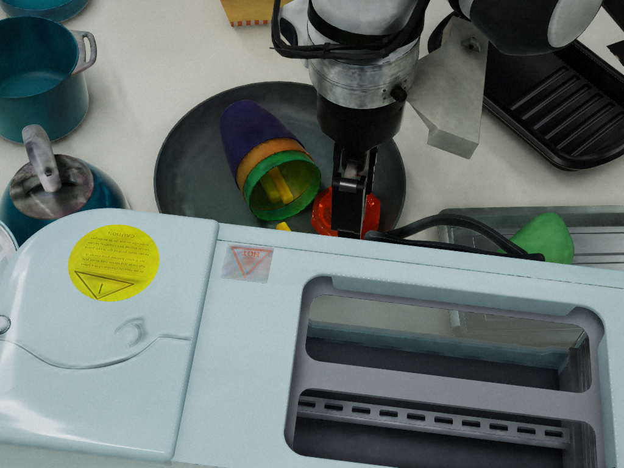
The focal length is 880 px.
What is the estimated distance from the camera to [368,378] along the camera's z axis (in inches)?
23.88

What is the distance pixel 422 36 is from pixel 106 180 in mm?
425

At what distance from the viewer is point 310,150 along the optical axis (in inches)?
36.79

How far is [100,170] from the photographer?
2.785 feet

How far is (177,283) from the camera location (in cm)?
60.8

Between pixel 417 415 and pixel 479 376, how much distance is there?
0.073 m

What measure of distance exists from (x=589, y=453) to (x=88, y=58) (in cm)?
67.6

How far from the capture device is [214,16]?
1.042 metres

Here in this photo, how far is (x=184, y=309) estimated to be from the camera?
0.599m

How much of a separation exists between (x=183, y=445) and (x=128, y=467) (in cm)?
5.2

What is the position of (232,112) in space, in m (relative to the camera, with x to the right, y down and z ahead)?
(-0.080, -0.123, 0.891)

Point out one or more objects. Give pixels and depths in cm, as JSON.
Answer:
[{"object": "yellow toy fry", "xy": [275, 197], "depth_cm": 88.2}, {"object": "teal kettle", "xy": [49, 179], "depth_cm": 75.4}, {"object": "orange cup", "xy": [254, 157], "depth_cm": 83.9}, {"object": "dark purple toy", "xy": [240, 122], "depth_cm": 87.3}]

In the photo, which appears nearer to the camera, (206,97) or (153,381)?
(153,381)

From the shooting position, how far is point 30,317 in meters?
0.589

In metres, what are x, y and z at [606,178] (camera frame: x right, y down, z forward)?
(0.314, -0.059, 0.941)

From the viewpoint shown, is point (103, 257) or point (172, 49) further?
point (172, 49)

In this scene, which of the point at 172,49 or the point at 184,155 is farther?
the point at 172,49

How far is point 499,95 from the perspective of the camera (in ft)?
3.260
